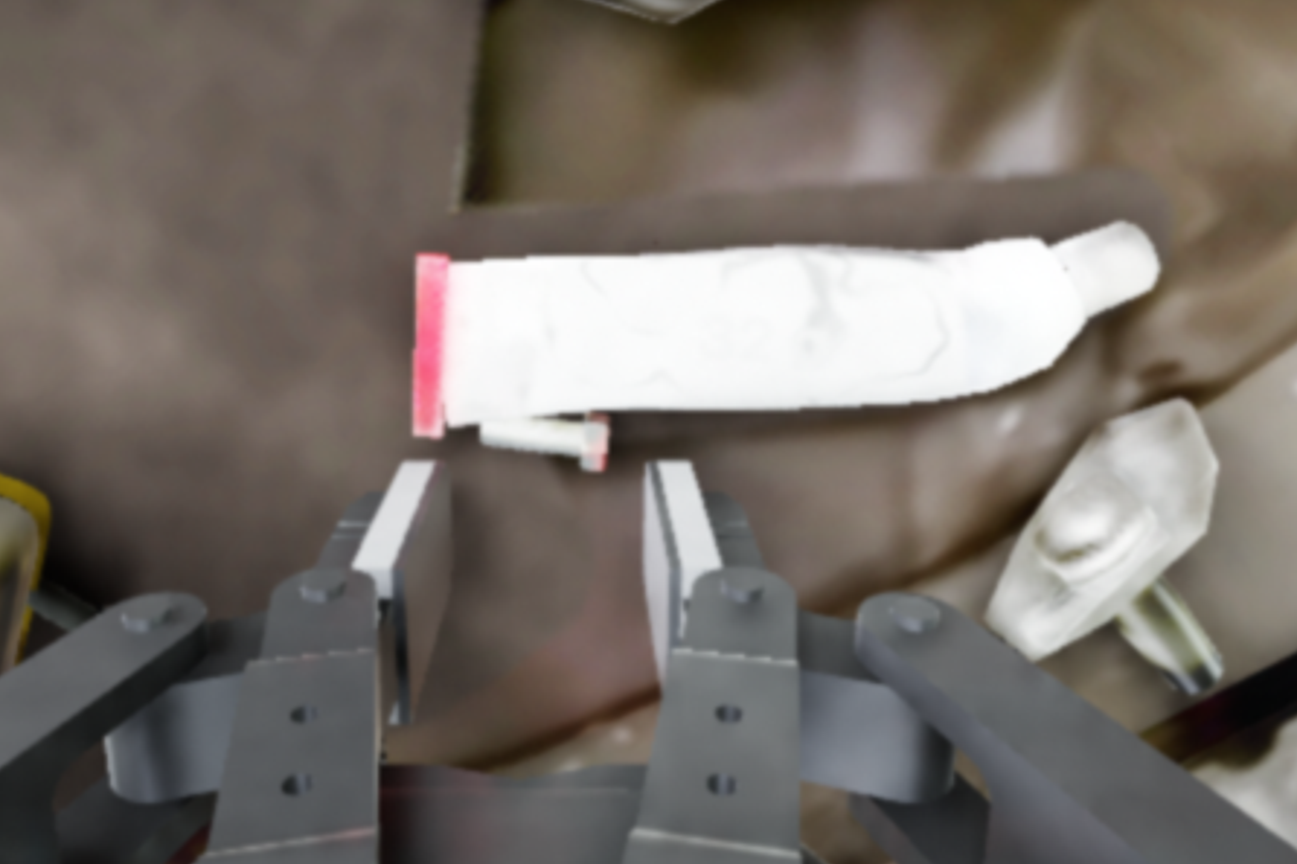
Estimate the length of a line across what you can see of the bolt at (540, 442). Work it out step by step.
Actual size ≈ 2.0 cm
Endpoints: (483, 442), (607, 442)
Size in the image = 607 − 483 = 124 px
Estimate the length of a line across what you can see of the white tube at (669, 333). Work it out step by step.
Actual size ≈ 9.8 cm
Endpoints: (416, 345), (1090, 314)
Size in the image = √((1090 − 416)² + (345 − 314)²) = 675 px
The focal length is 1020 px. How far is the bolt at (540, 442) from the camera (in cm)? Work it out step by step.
Distance from the camera = focal length × actual size / size in the image = 1020 × 2.0 / 124 = 16.5 cm
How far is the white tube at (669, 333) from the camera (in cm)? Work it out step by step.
Distance from the camera = focal length × actual size / size in the image = 1020 × 9.8 / 675 = 14.8 cm
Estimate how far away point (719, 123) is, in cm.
15.5
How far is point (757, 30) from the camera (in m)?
0.151
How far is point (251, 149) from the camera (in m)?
0.155
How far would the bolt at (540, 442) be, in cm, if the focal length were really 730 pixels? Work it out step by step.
Distance from the camera = focal length × actual size / size in the image = 730 × 2.0 / 124 = 11.8 cm
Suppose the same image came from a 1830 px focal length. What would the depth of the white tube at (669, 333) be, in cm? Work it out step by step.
Distance from the camera = focal length × actual size / size in the image = 1830 × 9.8 / 675 = 26.6 cm
